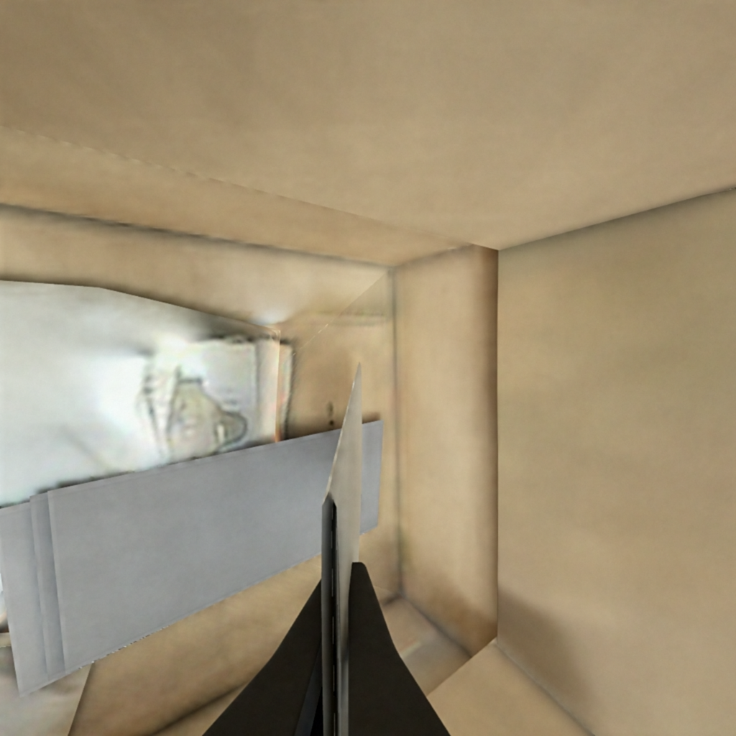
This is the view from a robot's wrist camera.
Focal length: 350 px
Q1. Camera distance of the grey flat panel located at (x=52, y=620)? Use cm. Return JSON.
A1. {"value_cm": 15.9}

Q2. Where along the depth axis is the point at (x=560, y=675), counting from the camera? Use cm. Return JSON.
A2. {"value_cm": 19.2}

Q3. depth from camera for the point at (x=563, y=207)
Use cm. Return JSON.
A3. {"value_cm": 13.5}

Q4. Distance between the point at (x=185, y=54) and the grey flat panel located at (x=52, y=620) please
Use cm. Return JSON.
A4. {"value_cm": 22.6}

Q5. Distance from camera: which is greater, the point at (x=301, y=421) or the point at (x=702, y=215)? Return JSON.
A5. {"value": "point at (x=301, y=421)"}

